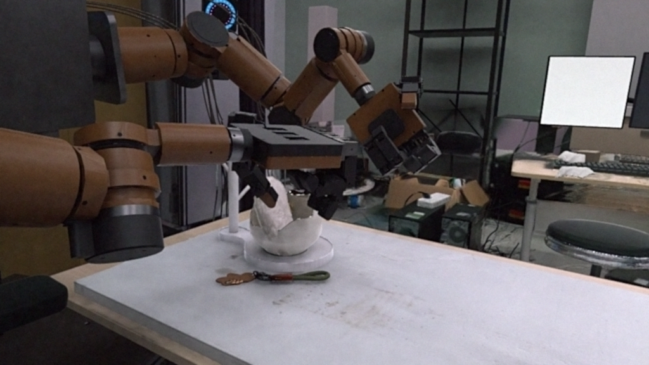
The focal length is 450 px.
The estimated depth of the keychain located at [246, 278] from the camera is 28.8 in.
As for the white stand located at [254, 254] and point [263, 16], the farther away is point [263, 16].
In this photo, of point [37, 330] and the dark padded slab located at [27, 294], the more distant one is point [37, 330].
By my estimate, point [126, 175] is 17.9 in from the camera.
The 3D distance between the keychain located at [246, 278] and point [263, 16] comes to 55.5 in.
